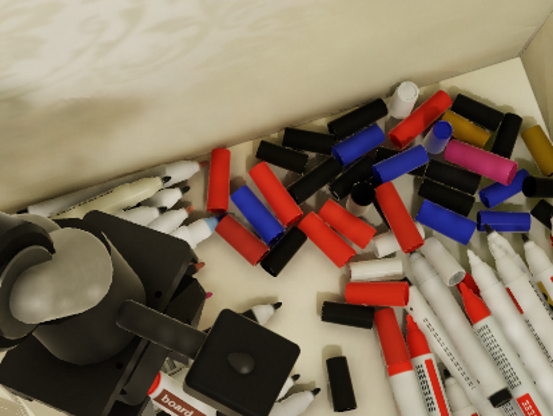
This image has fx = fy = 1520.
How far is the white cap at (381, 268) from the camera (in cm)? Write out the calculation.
Actual size ≈ 3.7 cm
Opposite edges: (348, 271), (401, 267)
Size in pixels = √((401 − 348)² + (271 − 267)²) = 53 px
Distance from the camera = focal length × actual size / size in pixels = 1520 × 3.7 / 53 = 106.1 cm
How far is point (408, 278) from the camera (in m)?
1.078
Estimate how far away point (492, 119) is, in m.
1.094
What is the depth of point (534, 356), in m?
1.049
